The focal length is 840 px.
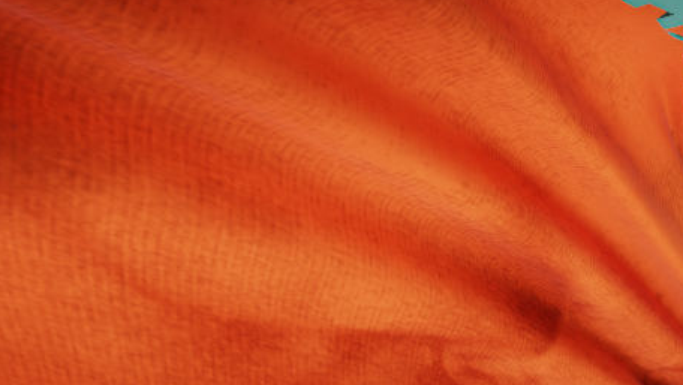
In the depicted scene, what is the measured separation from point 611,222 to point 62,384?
130 mm

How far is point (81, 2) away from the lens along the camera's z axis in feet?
0.356

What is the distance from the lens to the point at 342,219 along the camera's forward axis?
15.8 centimetres

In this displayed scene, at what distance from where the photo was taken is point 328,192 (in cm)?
15.7

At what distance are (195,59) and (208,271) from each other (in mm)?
41

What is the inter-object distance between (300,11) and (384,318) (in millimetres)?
66

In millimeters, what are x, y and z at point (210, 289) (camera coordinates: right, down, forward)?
(-23, 17, 149)

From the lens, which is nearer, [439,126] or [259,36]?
[259,36]

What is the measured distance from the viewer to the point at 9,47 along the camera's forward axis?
117 mm

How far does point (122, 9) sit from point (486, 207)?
0.274 feet

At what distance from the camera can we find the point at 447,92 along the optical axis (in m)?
0.161

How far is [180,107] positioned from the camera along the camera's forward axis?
0.135m

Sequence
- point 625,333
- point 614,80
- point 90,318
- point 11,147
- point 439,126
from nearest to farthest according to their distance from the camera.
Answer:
point 11,147, point 90,318, point 439,126, point 614,80, point 625,333

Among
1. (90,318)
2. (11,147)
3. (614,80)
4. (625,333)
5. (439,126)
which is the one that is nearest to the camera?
(11,147)

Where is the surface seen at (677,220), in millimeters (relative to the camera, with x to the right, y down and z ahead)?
(83, 7, 207)

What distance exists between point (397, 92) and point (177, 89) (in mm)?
42

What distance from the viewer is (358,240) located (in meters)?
0.160

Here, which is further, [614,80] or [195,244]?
[614,80]

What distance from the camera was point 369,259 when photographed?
0.161 m

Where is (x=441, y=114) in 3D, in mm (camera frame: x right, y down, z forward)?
(19, -15, 162)

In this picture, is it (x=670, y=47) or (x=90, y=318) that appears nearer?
(x=90, y=318)

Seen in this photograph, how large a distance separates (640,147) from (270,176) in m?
0.095

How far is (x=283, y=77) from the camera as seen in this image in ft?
0.431
